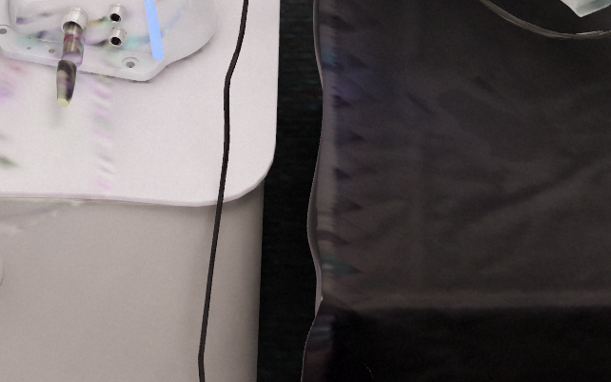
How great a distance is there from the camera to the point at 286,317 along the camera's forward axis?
3.116m

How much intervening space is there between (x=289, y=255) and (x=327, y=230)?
0.741 metres

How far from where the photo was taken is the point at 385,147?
2.509 m

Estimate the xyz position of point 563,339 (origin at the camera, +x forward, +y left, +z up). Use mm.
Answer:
(2390, -217, -125)

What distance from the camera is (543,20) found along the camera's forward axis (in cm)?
262.4

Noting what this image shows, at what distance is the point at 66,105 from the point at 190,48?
0.587 ft

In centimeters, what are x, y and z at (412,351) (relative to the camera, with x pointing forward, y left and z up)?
(240.5, -9.0, -13.6)

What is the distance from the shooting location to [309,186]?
325.5 centimetres

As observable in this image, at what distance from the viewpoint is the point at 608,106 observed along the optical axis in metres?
2.546

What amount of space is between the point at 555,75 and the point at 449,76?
9.6 cm

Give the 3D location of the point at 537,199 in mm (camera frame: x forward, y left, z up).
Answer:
(2465, -201, -7)

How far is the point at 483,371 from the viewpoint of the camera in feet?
7.919

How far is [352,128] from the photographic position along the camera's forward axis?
252.5 centimetres

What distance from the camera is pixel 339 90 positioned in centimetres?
255.8

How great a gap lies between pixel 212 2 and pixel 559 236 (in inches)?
21.05

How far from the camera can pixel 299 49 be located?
341.4 centimetres
